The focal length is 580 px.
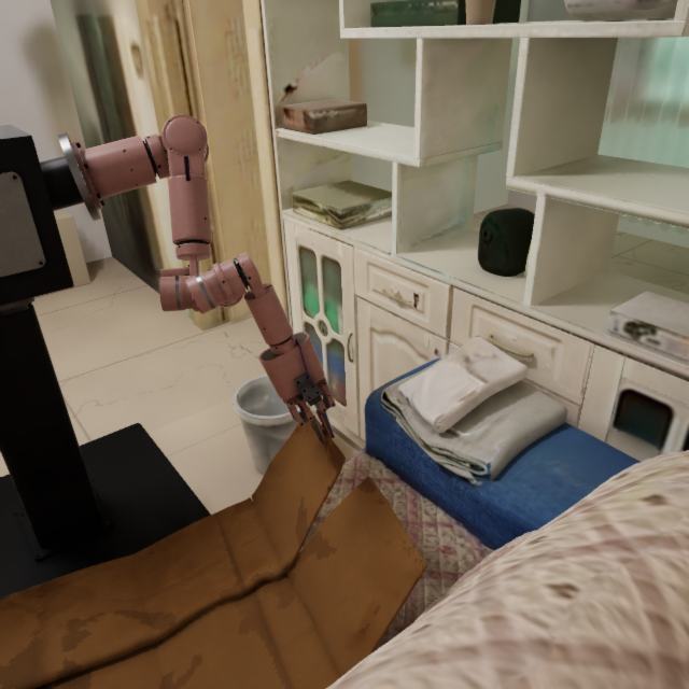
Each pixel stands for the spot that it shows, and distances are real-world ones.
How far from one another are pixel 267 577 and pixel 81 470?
0.539 meters

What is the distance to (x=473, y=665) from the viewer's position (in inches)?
17.20

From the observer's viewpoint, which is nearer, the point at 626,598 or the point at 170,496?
the point at 626,598

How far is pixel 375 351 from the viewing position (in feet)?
5.918

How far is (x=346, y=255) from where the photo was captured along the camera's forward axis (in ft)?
5.751

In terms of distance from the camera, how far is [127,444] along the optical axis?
1647 mm

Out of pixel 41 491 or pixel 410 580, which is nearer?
pixel 410 580

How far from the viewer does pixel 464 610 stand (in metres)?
0.517

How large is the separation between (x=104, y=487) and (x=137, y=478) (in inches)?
3.18

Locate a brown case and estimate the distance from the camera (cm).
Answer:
[305,121], 173.0 cm

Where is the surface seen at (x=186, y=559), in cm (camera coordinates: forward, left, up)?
(110.1, 30.2, -41.1)

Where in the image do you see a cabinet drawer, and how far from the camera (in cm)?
(573, 355), 121.3 cm

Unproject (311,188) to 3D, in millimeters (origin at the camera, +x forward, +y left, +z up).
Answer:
(1945, 111, 526)

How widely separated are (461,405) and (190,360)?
1821mm

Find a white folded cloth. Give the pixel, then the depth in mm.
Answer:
(459, 393), 1188 mm

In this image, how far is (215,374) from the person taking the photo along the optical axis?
259.2 cm

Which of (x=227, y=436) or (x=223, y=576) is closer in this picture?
(x=223, y=576)

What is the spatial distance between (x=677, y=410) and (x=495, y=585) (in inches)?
28.30

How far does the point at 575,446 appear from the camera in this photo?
3.730 ft

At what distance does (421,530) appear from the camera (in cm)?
117.5

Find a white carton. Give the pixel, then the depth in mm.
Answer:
(655, 328), 1061 mm
